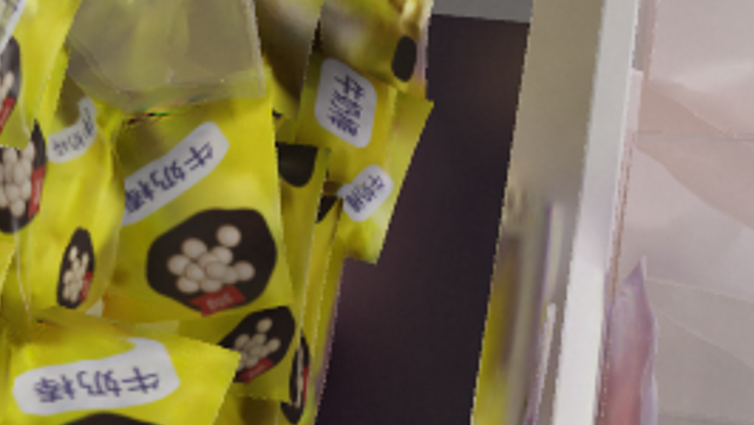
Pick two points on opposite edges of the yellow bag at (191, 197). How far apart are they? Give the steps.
Physical size ≈ 6.3 cm
Endpoints: (125, 204), (277, 189)
Size in pixels = √((277 - 125)² + (204 - 189)²) = 153 px
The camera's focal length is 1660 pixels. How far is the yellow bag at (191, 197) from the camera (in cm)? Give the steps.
Distance from the camera = focal length × physical size / size in pixels = 1660 × 6.3 / 153 = 68.4 cm
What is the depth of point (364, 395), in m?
1.032
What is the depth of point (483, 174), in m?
1.118
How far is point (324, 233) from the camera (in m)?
0.743
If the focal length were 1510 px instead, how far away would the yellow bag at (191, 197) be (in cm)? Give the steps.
Distance from the camera = focal length × physical size / size in pixels = 1510 × 6.3 / 153 = 62.2 cm
